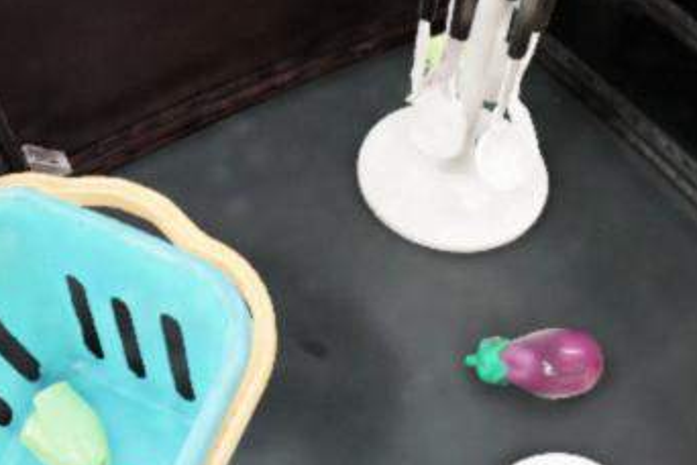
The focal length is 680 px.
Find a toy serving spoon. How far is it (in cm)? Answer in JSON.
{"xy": [431, 121], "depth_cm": 41.2}
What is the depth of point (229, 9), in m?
0.448
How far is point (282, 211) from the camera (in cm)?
45.1
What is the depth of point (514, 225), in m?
0.461
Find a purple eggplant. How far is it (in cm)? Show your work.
Location: (530, 362)
Opposite edges: (466, 363), (603, 363)
Size in pixels = 603 - 466 = 137 px
Real size ~ 7.9 cm
Depth = focal length * real size / size in pixels = 680 * 7.9 / 137 = 39.2 cm
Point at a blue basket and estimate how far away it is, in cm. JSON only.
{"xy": [151, 443], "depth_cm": 34.7}
